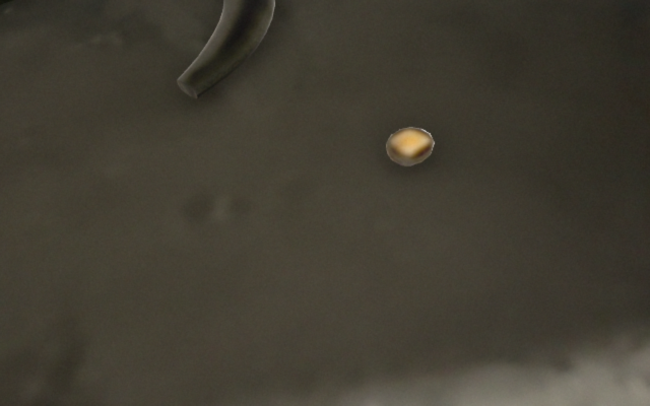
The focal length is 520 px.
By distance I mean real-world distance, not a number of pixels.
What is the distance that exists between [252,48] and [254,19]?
11mm

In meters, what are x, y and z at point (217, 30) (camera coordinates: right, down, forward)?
(-0.036, -0.059, 0.176)

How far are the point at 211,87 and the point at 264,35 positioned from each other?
29 millimetres

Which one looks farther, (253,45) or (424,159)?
(253,45)

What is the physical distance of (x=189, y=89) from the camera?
16.6cm

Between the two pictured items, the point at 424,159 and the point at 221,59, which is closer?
the point at 424,159

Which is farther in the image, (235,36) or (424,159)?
(235,36)

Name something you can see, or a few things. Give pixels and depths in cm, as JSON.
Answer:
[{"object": "bent dark strip", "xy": [232, 50], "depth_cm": 17.0}]

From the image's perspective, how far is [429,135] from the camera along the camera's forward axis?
14.2 centimetres

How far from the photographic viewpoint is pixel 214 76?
0.167 metres

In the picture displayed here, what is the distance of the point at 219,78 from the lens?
0.168 m

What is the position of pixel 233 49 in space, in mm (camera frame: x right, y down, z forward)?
(-30, -51, 170)

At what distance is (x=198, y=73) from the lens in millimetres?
166

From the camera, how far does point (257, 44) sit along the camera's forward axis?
0.176 metres

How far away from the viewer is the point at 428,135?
142 mm

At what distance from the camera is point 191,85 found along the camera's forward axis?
0.537 feet
